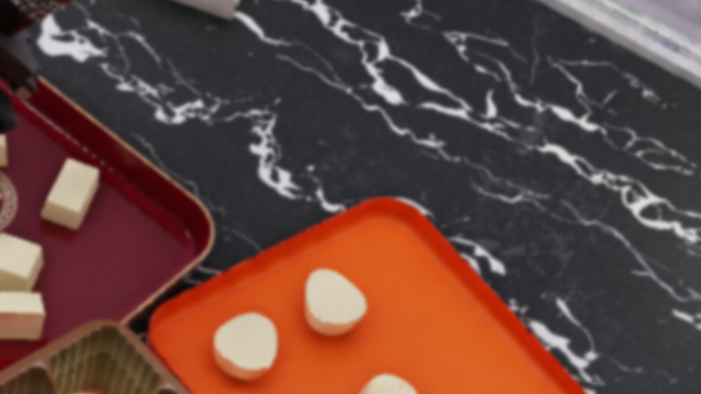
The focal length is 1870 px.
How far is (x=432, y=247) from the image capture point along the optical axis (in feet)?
3.431

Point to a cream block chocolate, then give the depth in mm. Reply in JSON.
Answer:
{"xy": [67, 203], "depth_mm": 979}

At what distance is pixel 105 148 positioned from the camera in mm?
1018

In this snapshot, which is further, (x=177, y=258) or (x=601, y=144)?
(x=601, y=144)

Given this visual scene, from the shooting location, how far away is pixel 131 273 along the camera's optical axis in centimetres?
97.8

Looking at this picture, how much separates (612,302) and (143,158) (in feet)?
0.907

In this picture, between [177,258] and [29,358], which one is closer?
[29,358]

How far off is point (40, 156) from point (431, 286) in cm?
22.6

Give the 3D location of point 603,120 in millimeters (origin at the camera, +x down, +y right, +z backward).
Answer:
(-47, 155, -1154)

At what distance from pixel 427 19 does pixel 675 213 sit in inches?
7.70

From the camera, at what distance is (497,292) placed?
1.041 meters

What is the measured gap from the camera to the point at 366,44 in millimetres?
1143

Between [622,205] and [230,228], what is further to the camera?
[622,205]

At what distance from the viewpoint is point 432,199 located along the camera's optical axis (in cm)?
107.4

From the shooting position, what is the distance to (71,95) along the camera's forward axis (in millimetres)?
1053

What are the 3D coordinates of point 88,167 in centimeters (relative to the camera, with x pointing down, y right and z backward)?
(-1.6, -14.1, -99.9)

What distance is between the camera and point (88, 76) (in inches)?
41.98

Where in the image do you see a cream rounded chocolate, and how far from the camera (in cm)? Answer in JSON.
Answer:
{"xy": [336, 311], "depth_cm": 97.9}

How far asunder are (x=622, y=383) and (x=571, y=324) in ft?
0.143
